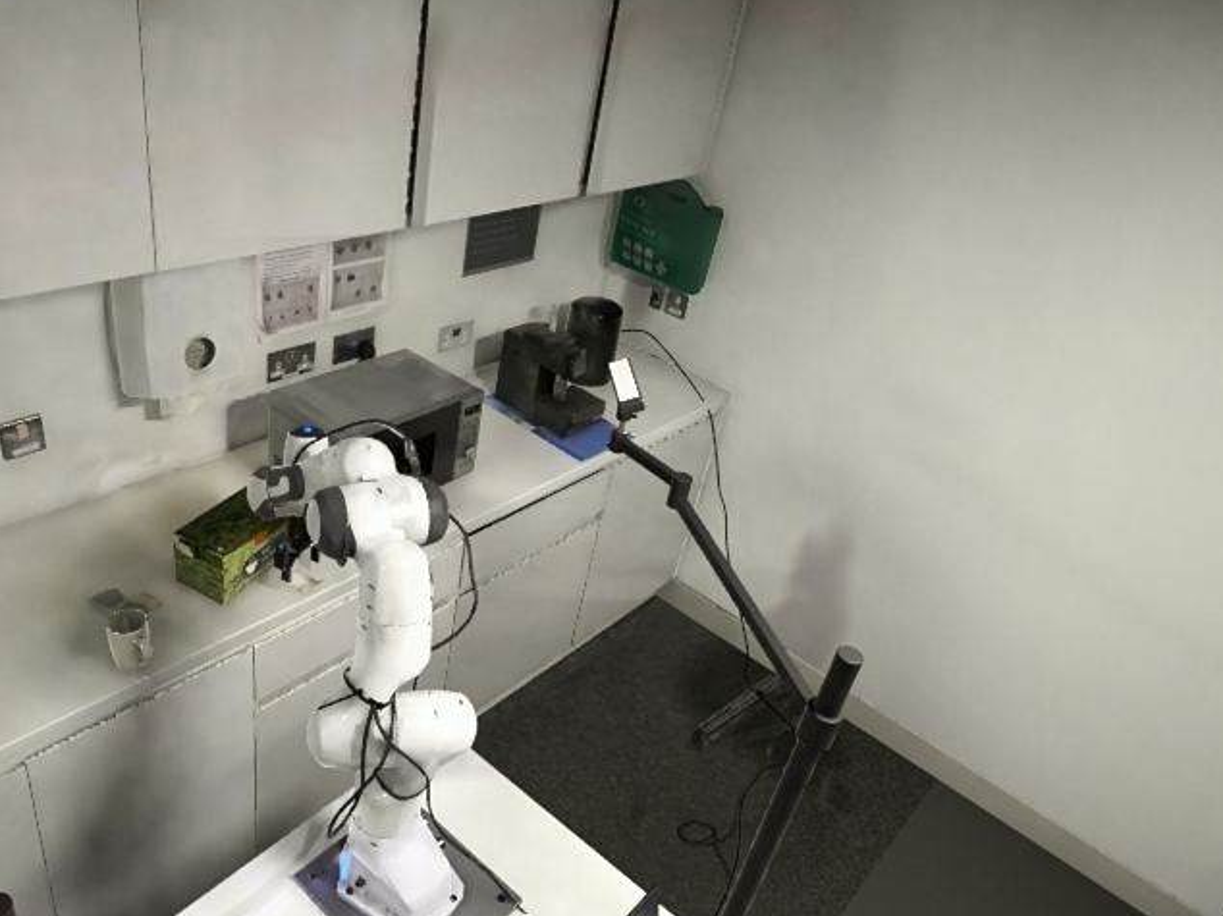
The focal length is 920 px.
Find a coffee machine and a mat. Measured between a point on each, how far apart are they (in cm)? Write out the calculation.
Coffee machine: pixel (541, 365), depth ≈ 262.5 cm
Mat: pixel (598, 436), depth ≈ 268.1 cm
Gap in the image plane ≈ 26.3 cm
Depth gap = 268.1 - 262.5 = 5.6 cm
Total distance = sqrt(gap in the image plane^2 + depth gap^2) = sqrt(26.3^2 + 5.6^2) = 26.9 cm
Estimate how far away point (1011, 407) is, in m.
2.468
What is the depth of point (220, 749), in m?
1.954
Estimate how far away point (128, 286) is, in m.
1.863
